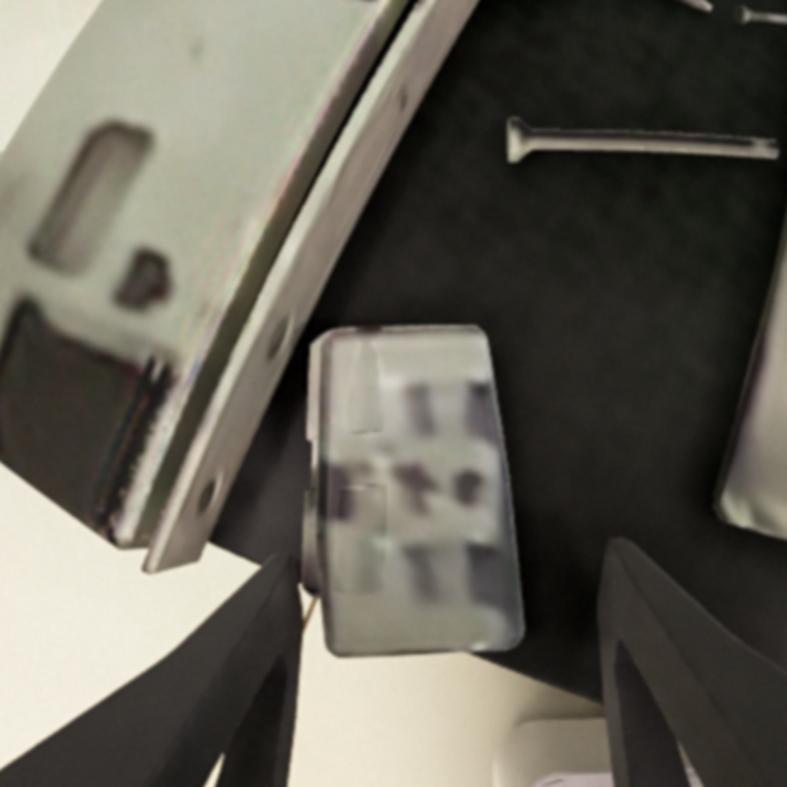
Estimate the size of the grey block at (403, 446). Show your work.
Physical size ≈ 4.6 cm
Endpoints: (397, 327), (415, 654)
Size in the image = √((415 - 397)² + (654 - 327)²) = 327 px
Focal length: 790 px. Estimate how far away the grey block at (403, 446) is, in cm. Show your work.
Depth = focal length × physical size / size in the image = 790 × 4.6 / 327 = 11.1 cm
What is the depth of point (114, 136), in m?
0.110
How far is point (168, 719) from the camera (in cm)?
6.9
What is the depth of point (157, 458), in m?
0.107
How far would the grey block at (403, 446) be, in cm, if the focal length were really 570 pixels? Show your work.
Depth = focal length × physical size / size in the image = 570 × 4.6 / 327 = 8.0 cm
